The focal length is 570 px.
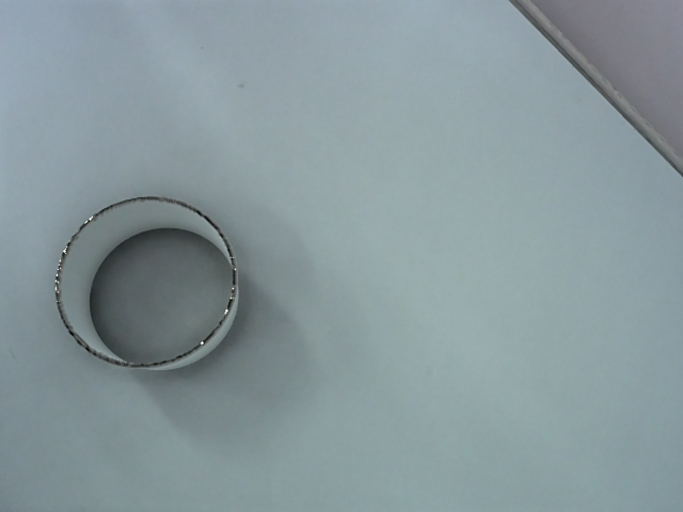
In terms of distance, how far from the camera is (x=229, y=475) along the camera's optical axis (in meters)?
0.238

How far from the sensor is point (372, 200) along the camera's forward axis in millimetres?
278

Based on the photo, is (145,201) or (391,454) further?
(391,454)

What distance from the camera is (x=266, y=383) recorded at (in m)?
0.250

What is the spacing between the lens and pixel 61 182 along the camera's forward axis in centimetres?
26.2

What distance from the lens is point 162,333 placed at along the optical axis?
0.250 metres

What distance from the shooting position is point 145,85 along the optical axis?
0.279 meters

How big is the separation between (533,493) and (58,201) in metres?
0.251

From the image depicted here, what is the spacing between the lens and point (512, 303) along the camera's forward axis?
0.895 feet

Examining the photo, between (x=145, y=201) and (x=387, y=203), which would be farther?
(x=387, y=203)

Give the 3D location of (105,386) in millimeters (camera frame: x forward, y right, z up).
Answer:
(241, -101, -56)

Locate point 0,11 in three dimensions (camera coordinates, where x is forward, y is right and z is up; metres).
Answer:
(0.280, -0.168, 0.121)

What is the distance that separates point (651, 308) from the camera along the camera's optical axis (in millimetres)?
281

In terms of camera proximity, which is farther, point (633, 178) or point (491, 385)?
point (633, 178)

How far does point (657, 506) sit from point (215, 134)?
0.268 m

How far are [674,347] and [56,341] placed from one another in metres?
0.288

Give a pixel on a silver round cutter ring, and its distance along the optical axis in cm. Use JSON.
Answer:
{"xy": [75, 276], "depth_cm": 23.0}

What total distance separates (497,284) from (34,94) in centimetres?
24.0
